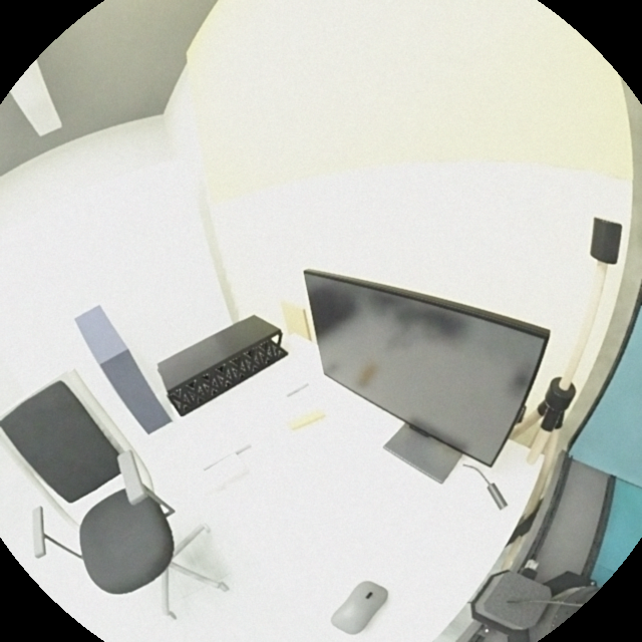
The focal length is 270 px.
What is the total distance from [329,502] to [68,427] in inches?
38.26

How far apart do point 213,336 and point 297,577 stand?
868 millimetres

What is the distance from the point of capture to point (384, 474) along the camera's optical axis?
52.9cm

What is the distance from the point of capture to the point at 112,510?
64.6cm

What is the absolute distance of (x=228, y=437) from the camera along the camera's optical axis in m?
0.692

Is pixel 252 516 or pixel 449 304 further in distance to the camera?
pixel 252 516

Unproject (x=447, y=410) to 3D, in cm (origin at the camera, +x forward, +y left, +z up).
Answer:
(46.2, -24.9, -17.6)

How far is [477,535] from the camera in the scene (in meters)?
0.341

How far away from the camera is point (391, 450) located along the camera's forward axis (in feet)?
1.874

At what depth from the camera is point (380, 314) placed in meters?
0.502

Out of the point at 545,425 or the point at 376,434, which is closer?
the point at 545,425

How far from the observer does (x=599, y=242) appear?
0.794 feet

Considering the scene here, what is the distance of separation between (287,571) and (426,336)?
1.735 feet

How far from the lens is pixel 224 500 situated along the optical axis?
20.17 inches

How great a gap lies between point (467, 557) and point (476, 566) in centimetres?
2.9

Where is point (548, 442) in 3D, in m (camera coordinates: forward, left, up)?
(0.428, -0.546, -0.293)

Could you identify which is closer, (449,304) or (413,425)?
(449,304)
